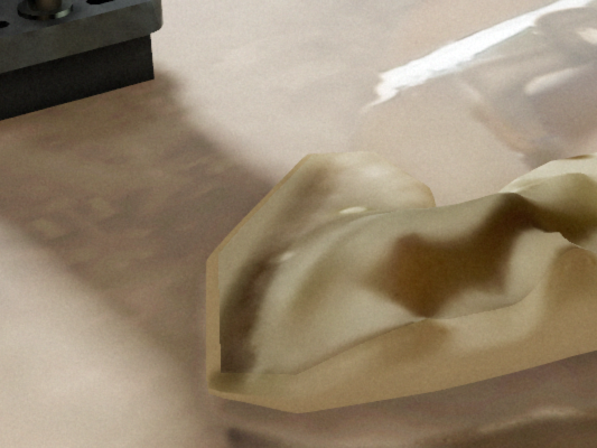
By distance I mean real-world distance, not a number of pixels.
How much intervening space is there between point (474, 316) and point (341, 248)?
0.036 meters

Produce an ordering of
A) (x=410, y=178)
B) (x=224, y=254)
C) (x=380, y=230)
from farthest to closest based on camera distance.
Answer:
(x=410, y=178) → (x=224, y=254) → (x=380, y=230)

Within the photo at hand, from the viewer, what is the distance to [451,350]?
0.297 m

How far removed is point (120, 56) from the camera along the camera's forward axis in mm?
440

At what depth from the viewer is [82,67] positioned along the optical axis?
43.5cm

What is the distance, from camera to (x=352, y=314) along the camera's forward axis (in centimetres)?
30.1

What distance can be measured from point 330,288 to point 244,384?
2.8 centimetres

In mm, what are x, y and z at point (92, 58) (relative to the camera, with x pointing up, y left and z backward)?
(49, 61, -435)

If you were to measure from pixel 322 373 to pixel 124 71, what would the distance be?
17.7 centimetres

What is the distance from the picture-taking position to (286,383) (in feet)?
0.964

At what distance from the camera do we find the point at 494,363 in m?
0.302

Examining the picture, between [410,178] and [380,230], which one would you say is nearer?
[380,230]

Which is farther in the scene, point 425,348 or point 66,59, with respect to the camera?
point 66,59

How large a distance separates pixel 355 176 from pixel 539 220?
0.068 m

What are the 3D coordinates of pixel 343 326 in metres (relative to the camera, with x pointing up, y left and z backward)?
(-0.021, -0.009, -0.300)

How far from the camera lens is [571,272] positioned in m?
0.299

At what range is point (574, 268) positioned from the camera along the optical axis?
299 mm
